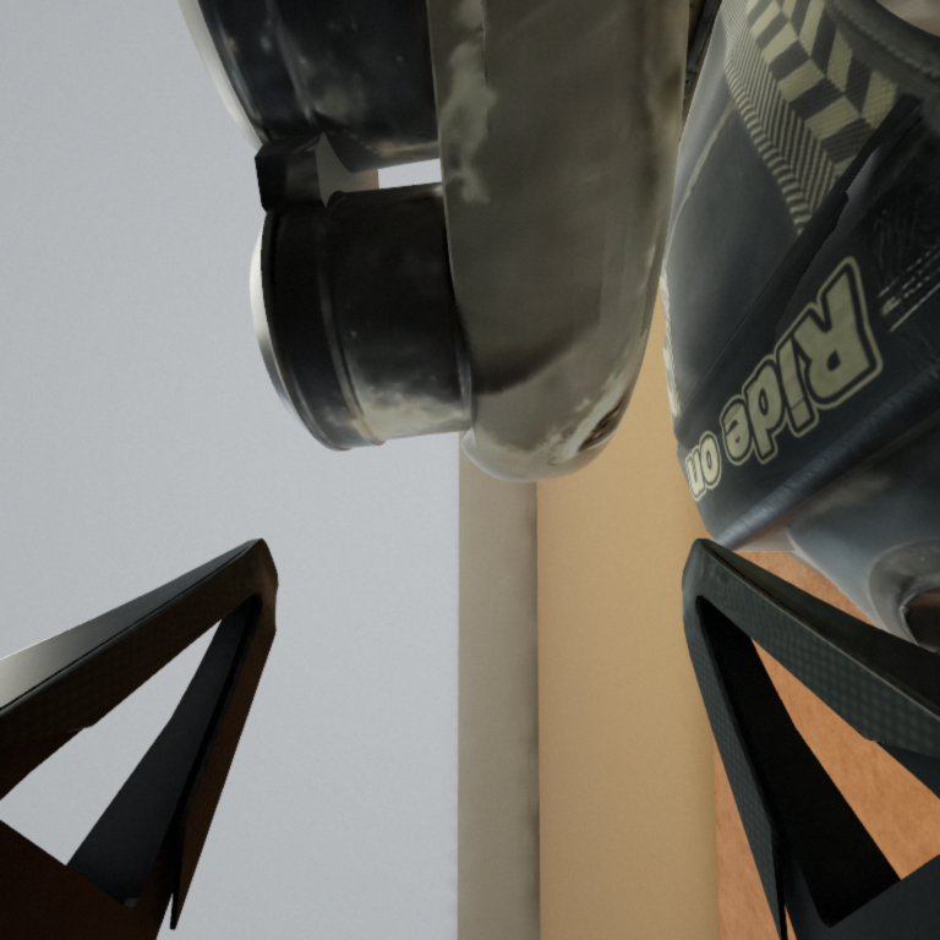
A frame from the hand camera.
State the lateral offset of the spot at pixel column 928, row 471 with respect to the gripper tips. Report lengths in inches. right by 6.9
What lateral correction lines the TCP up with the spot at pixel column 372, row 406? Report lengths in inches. left by 1.5
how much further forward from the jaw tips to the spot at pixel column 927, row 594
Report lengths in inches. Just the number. 2.6
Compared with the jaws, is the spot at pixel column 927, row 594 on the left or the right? right
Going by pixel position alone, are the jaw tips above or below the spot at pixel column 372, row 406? below
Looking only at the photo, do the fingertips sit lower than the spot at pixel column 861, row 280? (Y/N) Y
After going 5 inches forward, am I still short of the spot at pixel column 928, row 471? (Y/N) N
